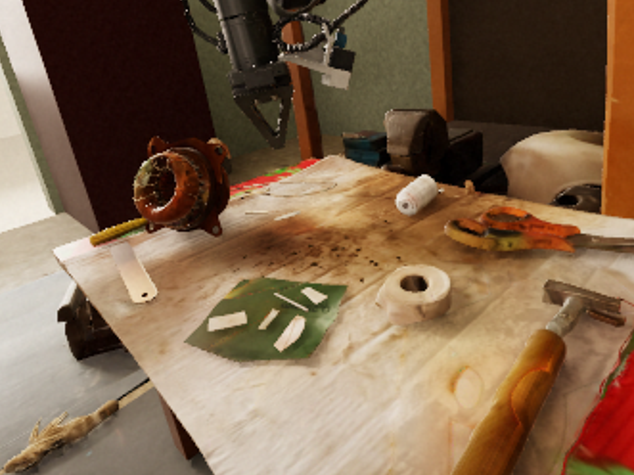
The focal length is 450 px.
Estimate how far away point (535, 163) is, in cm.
73.2
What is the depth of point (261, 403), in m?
0.299
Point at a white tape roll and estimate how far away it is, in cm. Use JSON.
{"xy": [414, 303], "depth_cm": 35.4}
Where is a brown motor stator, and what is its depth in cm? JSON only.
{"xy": [190, 194], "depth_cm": 51.9}
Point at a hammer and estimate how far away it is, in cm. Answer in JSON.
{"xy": [521, 403], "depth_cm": 25.0}
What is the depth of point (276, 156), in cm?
213.0
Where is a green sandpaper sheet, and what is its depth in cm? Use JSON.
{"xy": [238, 343], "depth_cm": 35.5}
